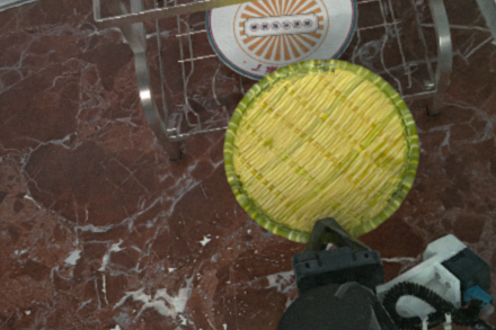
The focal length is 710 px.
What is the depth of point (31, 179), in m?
0.874
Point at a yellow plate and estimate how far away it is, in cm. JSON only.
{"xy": [364, 150], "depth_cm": 66.3}
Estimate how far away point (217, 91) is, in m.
0.886
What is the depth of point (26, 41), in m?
0.952
